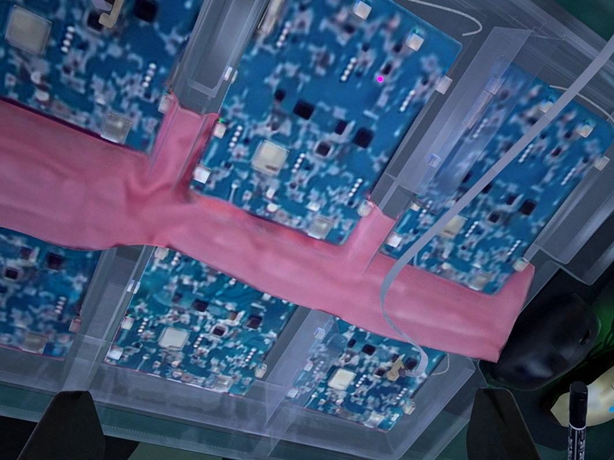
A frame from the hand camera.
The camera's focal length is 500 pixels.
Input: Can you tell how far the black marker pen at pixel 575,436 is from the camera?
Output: 324mm
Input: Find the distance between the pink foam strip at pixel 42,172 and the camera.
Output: 268mm
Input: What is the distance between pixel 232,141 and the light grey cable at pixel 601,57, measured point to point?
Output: 199mm
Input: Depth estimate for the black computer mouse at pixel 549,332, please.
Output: 447mm
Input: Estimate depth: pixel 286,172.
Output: 302mm
